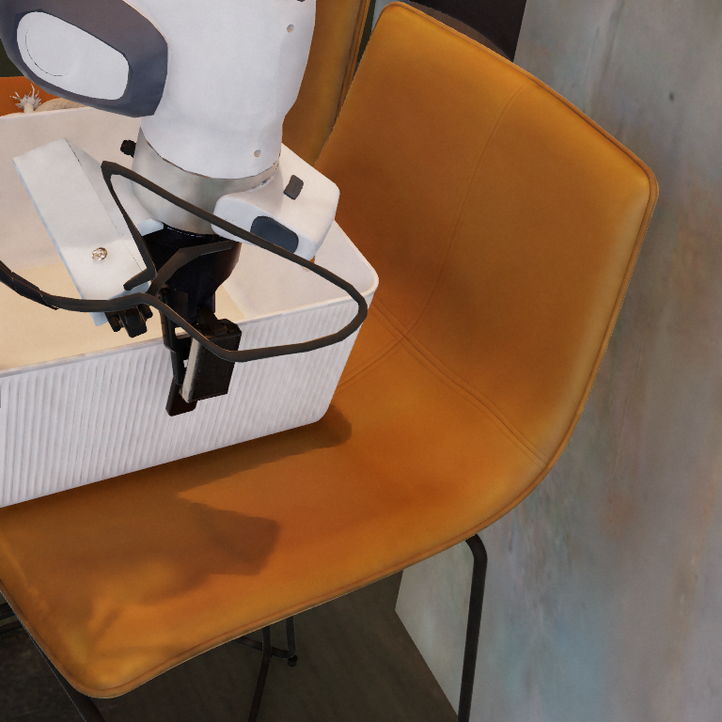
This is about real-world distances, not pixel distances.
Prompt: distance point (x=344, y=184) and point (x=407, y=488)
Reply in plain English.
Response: Just about 32.8 cm.

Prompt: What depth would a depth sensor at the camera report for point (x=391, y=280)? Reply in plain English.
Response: 119.3 cm, roughly.

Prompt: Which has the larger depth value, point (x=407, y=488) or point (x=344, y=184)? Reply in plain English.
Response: Point (x=344, y=184) is further away.

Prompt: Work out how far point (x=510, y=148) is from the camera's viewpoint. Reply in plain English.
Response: Depth: 105.3 cm.

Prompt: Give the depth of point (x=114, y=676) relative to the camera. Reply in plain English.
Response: Depth: 83.2 cm.

